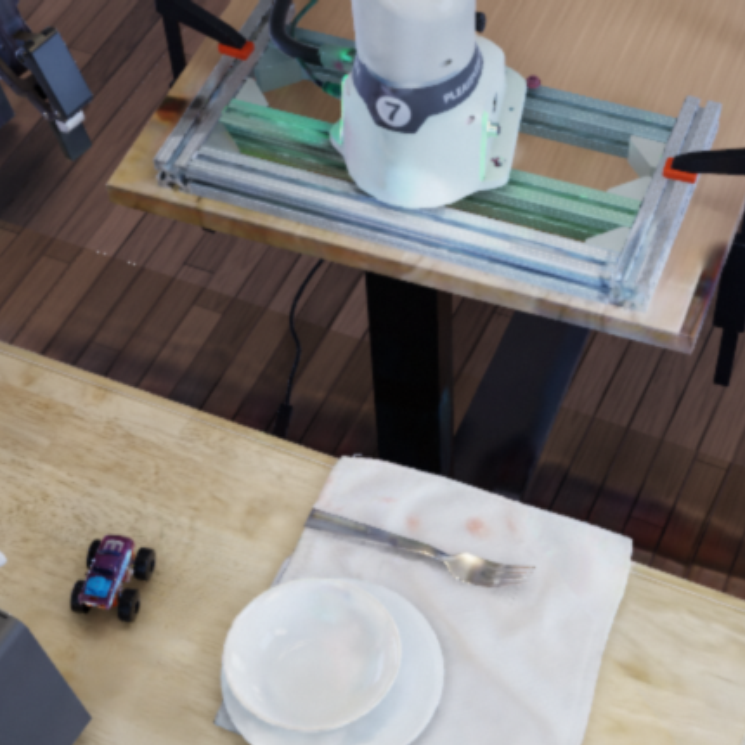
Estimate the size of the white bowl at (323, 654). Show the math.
Real span ≈ 13.6 cm
Edges: (223, 655), (401, 655)
Span in pixels = 401 − 223 = 178 px
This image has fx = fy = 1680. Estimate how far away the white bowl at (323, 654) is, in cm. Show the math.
Depth = focal length × real span ÷ span in pixels = 1680 × 13.6 ÷ 178 = 128.4 cm
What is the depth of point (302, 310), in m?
2.765
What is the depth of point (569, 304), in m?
1.629
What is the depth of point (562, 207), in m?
1.649
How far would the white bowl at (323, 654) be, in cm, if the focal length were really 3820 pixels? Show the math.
Depth = focal length × real span ÷ span in pixels = 3820 × 13.6 ÷ 178 = 291.9 cm
